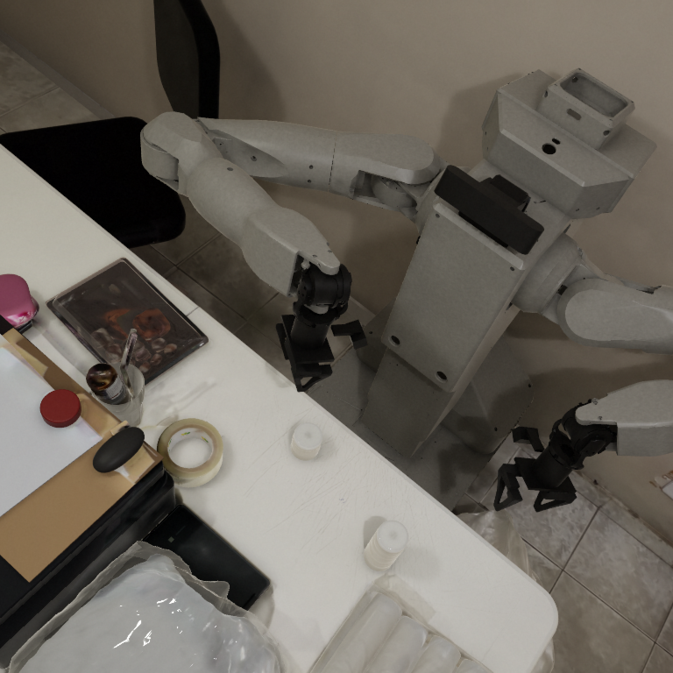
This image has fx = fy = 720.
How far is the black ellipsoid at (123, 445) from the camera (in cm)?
103.9
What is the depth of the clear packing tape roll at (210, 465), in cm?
128.1
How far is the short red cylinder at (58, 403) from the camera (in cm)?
114.5
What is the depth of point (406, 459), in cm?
192.9
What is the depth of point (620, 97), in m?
1.234
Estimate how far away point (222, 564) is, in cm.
119.1
